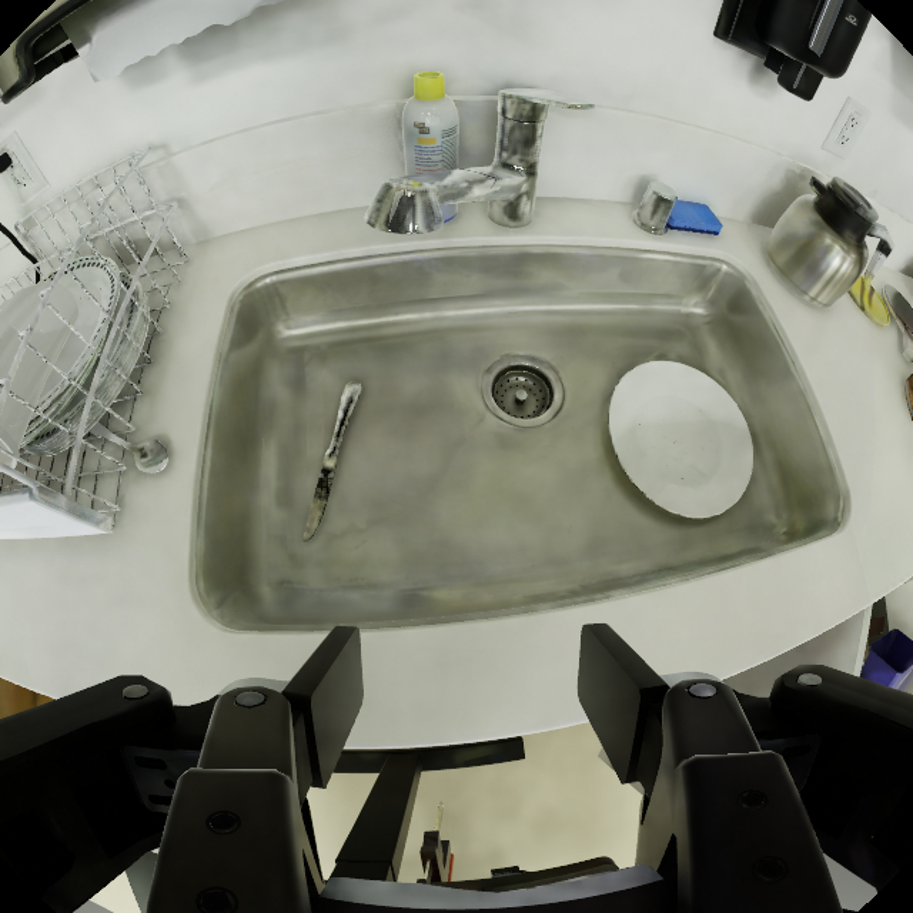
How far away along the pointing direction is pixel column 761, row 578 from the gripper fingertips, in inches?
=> 8.8 inches
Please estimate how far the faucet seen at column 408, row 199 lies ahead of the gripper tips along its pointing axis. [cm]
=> 13.8 centimetres
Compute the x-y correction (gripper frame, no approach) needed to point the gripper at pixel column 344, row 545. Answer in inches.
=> 5.3 inches left and 1.4 inches down
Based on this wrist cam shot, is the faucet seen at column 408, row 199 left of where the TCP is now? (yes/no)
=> yes
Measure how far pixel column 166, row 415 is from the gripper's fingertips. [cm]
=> 43.2 centimetres
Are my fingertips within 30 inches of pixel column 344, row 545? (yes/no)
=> yes
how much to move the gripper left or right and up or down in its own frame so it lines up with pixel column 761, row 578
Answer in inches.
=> 11.4 inches right and 2.2 inches down
